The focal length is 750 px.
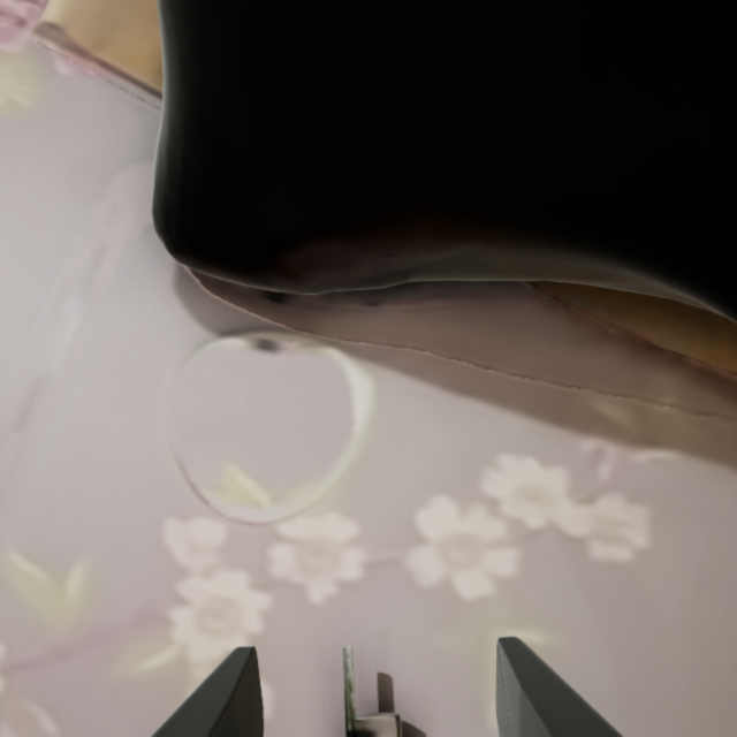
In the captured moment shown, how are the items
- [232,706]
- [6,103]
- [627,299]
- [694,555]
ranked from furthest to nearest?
1. [6,103]
2. [627,299]
3. [694,555]
4. [232,706]

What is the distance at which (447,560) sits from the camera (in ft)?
0.655

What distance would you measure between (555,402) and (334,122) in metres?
0.099

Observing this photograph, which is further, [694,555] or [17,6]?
[17,6]

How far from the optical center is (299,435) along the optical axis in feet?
0.692

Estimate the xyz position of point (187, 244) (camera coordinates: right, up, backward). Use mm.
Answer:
(-51, 35, -210)

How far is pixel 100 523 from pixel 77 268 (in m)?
0.078

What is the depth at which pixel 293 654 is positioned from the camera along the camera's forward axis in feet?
0.631

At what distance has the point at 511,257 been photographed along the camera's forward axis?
0.194 metres

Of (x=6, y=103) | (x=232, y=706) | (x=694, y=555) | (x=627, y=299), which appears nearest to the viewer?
(x=232, y=706)

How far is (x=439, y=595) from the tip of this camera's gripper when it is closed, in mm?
89

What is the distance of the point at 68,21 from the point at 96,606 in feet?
0.635

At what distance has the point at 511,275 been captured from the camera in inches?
8.19

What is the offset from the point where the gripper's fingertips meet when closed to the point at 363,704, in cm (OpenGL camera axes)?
(-0.3, -3.9, -7.8)

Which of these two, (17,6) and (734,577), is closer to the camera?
(734,577)

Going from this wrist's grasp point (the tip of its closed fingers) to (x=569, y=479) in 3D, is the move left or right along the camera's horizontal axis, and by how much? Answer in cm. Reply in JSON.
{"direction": "right", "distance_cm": 5.4}

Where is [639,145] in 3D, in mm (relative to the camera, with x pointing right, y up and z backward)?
(57, 47, -158)

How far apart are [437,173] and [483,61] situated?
2.9 centimetres

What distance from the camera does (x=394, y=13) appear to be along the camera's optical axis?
0.145 m

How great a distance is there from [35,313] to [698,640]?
0.206 metres

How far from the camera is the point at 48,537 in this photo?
20.2 cm

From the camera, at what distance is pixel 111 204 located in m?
0.236

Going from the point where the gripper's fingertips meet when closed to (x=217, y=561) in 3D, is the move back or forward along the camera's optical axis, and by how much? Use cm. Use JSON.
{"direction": "forward", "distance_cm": 9.0}

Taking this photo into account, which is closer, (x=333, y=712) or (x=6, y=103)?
(x=333, y=712)

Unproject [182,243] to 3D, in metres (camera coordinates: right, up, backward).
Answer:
(-0.052, 0.035, -0.211)

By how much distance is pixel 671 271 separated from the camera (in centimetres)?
18.4

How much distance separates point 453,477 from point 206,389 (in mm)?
74
